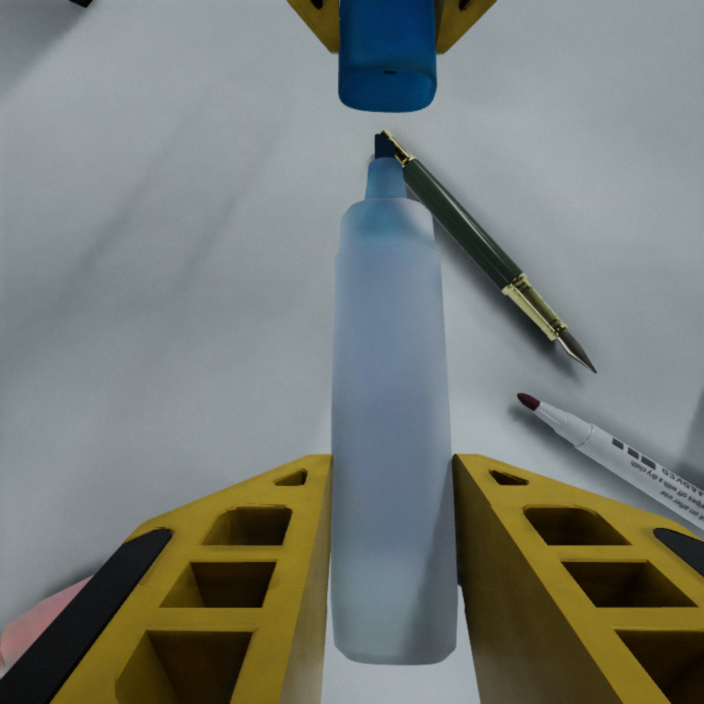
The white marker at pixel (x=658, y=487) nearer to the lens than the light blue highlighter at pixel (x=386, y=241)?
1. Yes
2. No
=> 2
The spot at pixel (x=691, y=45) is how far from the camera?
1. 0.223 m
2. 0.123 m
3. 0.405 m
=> 1
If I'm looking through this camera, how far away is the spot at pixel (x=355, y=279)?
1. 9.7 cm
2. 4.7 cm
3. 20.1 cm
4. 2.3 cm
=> 1
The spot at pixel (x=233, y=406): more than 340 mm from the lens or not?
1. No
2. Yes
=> 1
